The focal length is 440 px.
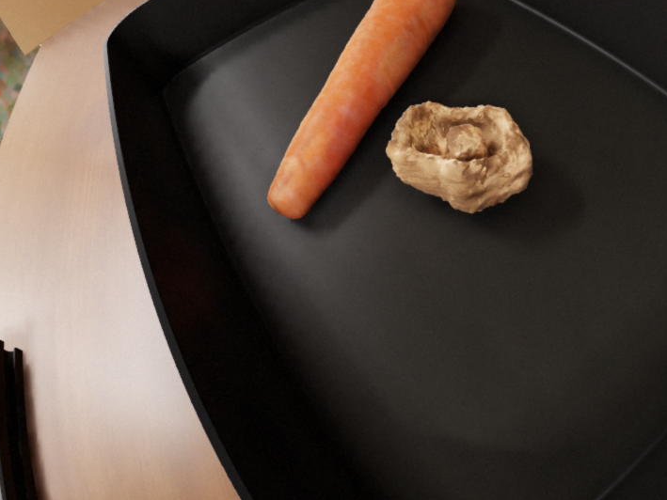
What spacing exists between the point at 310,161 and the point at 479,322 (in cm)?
6.8

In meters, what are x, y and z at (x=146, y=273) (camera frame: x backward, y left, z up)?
(-0.096, 0.043, -0.006)

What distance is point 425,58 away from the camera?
0.538 ft

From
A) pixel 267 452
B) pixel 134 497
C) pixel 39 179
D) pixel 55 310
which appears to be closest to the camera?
pixel 267 452

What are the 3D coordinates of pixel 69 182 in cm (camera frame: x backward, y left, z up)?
(-20.4, 14.1, 3.1)

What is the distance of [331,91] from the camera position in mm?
137

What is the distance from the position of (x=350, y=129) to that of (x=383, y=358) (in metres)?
0.071

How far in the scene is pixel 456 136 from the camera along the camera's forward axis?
113 mm

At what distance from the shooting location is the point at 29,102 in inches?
10.99

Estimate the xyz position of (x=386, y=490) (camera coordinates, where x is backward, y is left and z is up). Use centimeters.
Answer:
(-9.7, -1.0, -5.9)

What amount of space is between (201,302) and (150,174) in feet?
0.165

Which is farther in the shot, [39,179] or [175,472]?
[39,179]

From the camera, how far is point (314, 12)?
0.669 ft

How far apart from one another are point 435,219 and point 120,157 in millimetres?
96

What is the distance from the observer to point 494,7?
171 millimetres

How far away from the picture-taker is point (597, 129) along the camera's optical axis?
0.126 metres

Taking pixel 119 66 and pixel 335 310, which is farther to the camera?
pixel 119 66

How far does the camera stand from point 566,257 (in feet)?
0.361

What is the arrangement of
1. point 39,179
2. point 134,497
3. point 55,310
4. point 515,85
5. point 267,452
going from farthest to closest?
1. point 39,179
2. point 55,310
3. point 515,85
4. point 134,497
5. point 267,452

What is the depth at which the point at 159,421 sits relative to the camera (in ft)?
0.423

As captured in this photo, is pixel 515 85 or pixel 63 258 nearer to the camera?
pixel 515 85

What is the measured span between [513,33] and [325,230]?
0.117m

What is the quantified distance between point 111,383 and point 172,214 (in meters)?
0.067
